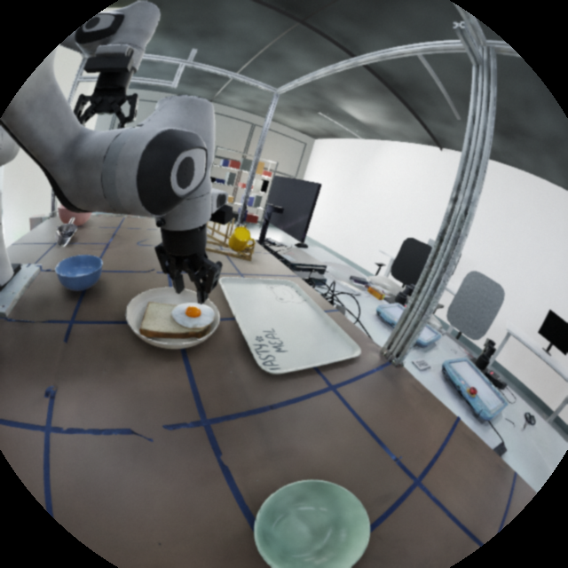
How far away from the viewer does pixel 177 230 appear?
0.919 ft

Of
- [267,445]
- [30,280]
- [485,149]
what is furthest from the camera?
[30,280]

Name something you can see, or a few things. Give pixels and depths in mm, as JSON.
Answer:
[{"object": "blue bowl", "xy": [74, 275], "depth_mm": 413}, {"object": "white rectangular tray", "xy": [295, 326], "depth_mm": 550}, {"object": "metal scoop", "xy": [64, 239], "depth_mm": 575}, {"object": "light green bowl", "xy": [332, 529], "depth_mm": 144}, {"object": "bread slice", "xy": [159, 316], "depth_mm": 406}]

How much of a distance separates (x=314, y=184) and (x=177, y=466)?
45.71 inches

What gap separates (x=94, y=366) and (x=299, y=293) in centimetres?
59.8

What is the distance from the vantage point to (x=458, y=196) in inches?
14.13

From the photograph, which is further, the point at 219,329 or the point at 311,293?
the point at 311,293

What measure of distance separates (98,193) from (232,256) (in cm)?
72.7

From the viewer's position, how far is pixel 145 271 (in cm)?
58.1

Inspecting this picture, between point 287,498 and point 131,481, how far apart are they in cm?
18.0

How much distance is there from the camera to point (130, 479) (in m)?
0.15

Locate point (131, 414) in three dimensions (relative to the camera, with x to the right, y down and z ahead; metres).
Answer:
(-0.209, 0.179, 0.225)

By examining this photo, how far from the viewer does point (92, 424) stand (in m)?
0.18

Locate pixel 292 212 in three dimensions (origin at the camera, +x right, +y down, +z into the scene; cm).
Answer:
(4.7, -39.9, 122.3)

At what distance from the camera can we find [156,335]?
36.5cm

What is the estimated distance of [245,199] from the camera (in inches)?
51.97

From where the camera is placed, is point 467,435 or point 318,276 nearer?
point 467,435

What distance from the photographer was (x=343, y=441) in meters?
0.28
